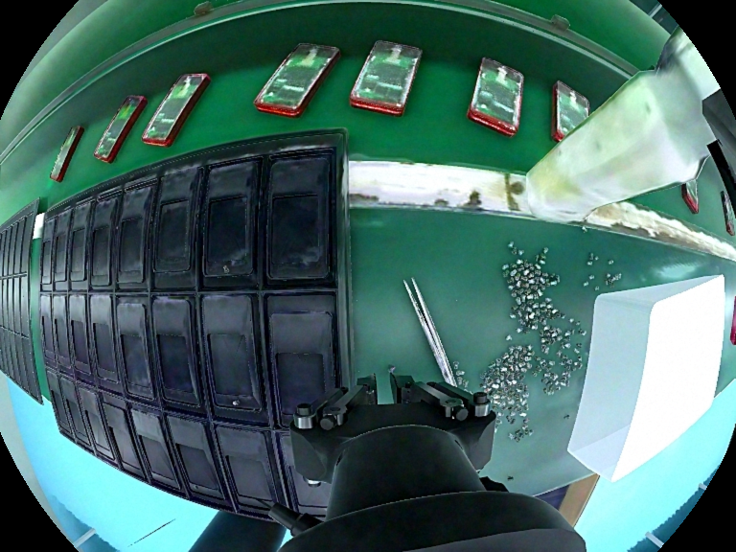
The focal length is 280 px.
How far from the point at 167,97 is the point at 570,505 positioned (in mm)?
1171

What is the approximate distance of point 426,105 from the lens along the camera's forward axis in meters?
0.268

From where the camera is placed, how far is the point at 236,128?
0.880 feet

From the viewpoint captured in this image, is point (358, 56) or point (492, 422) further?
point (358, 56)

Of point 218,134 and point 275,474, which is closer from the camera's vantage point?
point 275,474

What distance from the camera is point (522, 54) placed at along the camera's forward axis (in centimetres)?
27.8

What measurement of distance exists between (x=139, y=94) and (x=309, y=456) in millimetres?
562

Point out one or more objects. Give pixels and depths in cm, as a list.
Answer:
- black tray [333, 301]: 23.4 cm

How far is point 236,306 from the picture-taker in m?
0.229

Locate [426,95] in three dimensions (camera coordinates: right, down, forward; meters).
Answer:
(0.069, -0.211, 0.270)

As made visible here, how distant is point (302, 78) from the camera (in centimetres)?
25.7

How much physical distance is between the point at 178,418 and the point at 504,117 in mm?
493

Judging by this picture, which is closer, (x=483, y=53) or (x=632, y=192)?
(x=632, y=192)

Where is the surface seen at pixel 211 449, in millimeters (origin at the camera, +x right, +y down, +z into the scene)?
(-167, 186, 220)

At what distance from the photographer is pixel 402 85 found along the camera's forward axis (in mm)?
255

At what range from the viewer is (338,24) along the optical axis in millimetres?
282

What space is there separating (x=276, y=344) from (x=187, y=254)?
0.129m

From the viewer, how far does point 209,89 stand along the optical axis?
0.275 metres
